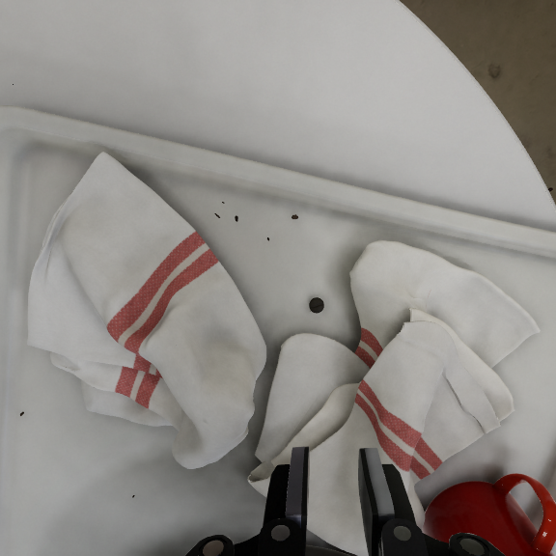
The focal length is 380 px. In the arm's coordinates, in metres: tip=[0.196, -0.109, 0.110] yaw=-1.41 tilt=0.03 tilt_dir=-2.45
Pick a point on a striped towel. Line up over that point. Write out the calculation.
Striped towel: pixel (179, 339)
Where the gripper would land: (323, 355)
Gap right in the picture ≈ -0.082 m
Gap up in the picture ≈ 0.033 m
Picture right, in the arm's axes = (cos(yaw), sin(yaw)) = (cos(-1.41), sin(-1.41)) = (0.160, -0.987)
Picture up, in the arm's axes = (-sin(yaw), cos(yaw)) = (0.987, 0.160)
Move = gap right × picture right + gap up × picture up = -0.082 × (0.160, -0.987) + 0.033 × (0.987, 0.160) = (0.019, 0.086) m
Goal = tip + move = (0.196, -0.109) + (0.019, 0.086) = (0.215, -0.023) m
Length of the move = √(0.019² + 0.086²) = 0.088 m
Lined up before moving (within 0.02 m)? 0.088 ≥ 0.02, so no
